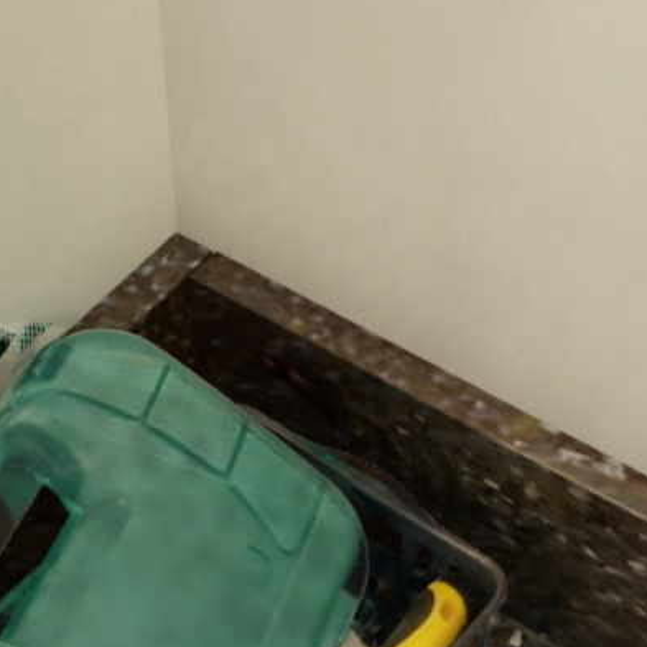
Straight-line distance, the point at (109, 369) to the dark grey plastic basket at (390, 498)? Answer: About 136 mm
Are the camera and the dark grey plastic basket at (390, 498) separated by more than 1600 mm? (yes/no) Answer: No
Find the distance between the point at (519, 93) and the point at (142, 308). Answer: About 232 mm
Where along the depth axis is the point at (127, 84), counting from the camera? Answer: About 827 mm
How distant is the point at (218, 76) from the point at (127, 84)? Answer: About 38 mm
